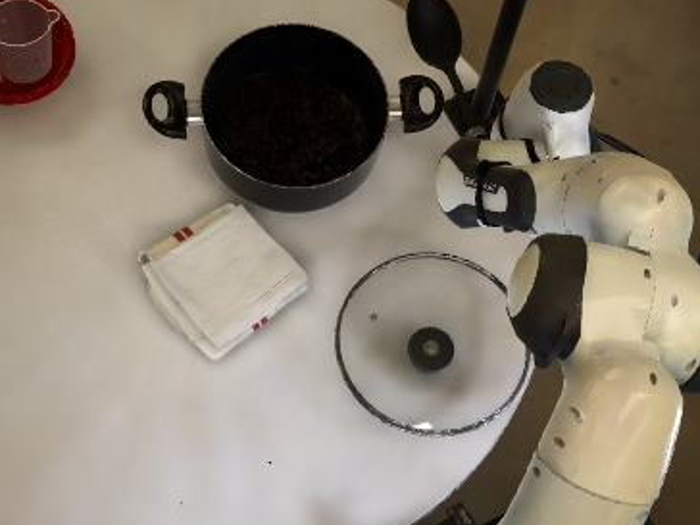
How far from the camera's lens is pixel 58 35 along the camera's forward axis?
2.12 metres

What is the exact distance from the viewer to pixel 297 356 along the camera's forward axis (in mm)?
2012

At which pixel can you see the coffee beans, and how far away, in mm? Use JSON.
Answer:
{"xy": [274, 108], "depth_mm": 2140}

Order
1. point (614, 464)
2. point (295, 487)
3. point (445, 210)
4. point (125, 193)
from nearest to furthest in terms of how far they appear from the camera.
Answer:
point (614, 464) < point (445, 210) < point (295, 487) < point (125, 193)

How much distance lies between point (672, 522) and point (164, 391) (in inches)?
44.21

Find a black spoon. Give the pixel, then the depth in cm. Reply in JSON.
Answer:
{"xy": [424, 16], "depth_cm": 213.3}

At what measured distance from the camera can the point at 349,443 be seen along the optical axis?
197.0 centimetres

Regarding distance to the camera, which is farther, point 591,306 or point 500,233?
point 500,233

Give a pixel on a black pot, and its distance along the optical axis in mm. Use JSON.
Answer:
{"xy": [264, 58], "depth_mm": 2151}

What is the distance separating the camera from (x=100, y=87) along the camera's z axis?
84.57 inches

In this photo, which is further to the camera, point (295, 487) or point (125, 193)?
point (125, 193)

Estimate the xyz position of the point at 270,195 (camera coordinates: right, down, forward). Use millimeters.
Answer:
(-101, -85, 2017)

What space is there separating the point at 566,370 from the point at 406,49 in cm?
95.1

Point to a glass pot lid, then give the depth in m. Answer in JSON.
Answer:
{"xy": [427, 362], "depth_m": 1.987}

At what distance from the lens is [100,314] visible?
2.01 meters

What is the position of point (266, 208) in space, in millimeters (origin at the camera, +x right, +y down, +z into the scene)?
(-108, -70, 2059)

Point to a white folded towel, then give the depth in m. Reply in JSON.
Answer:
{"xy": [216, 291], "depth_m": 2.013}

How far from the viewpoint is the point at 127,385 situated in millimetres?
1978

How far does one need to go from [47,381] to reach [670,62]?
5.287 feet

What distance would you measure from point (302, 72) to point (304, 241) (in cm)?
24.9

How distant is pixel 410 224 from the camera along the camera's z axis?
210.3cm

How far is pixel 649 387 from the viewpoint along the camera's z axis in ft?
4.23
